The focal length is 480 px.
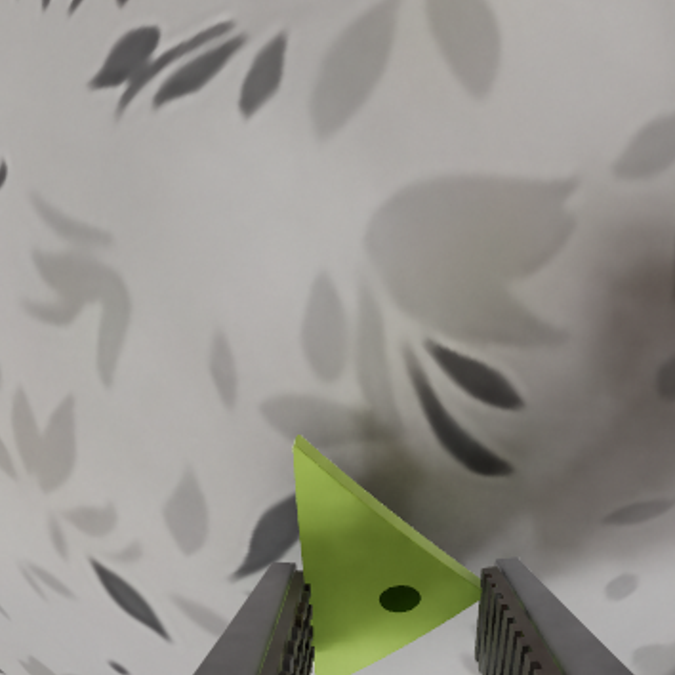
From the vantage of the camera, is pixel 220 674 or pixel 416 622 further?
pixel 416 622

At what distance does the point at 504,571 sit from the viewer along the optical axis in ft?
0.254

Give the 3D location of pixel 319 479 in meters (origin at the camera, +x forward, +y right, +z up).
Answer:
(0.075, -0.003, -0.023)

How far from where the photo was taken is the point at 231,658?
0.053 metres

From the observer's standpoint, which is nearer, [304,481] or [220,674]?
[220,674]

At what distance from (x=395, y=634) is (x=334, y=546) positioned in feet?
0.088

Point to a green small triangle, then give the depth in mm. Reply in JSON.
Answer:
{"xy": [342, 557], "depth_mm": 79}

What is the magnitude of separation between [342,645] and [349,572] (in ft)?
0.072

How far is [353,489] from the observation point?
0.253 feet

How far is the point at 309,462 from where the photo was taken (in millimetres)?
74

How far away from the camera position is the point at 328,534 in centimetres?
7.8

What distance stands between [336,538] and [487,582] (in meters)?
0.028

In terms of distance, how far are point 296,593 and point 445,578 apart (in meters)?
0.027

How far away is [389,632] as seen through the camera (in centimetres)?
8.4

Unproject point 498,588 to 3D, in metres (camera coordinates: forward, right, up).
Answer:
(0.073, 0.027, -0.044)

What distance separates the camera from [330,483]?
0.247 ft

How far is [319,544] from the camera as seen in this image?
79mm
